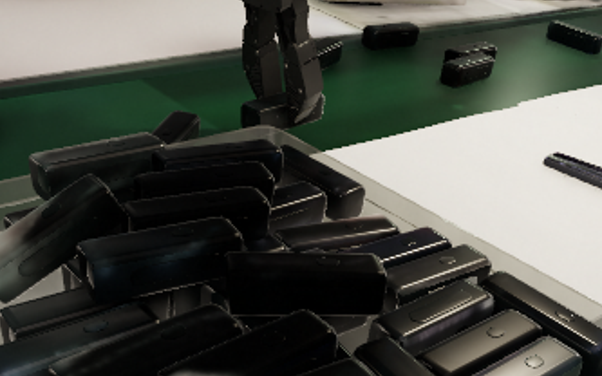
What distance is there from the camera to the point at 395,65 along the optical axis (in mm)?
1159

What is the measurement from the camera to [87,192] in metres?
0.508

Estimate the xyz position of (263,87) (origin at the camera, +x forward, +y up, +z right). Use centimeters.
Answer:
(82.5, 10.2, -3.8)

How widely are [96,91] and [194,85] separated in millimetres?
119

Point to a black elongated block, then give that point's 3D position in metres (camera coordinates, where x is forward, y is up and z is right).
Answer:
(543, 364), at (0.463, -0.105, 0.145)

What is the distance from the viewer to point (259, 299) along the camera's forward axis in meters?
0.458

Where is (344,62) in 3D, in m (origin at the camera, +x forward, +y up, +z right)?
(1.143, 0.177, 0.062)

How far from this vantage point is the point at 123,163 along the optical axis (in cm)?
57.3

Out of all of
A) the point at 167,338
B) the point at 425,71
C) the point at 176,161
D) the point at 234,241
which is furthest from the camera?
the point at 425,71

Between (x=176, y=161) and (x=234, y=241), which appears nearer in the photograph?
(x=234, y=241)

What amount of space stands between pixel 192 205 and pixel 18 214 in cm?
12.5

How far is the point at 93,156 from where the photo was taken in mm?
560

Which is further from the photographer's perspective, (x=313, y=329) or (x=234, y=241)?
(x=234, y=241)

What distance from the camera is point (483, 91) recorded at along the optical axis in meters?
1.109

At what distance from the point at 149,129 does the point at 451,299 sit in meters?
0.444

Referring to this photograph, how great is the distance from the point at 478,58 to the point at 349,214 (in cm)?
56.0

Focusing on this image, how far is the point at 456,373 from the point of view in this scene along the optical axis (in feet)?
1.466

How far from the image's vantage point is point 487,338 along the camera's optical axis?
0.479 metres
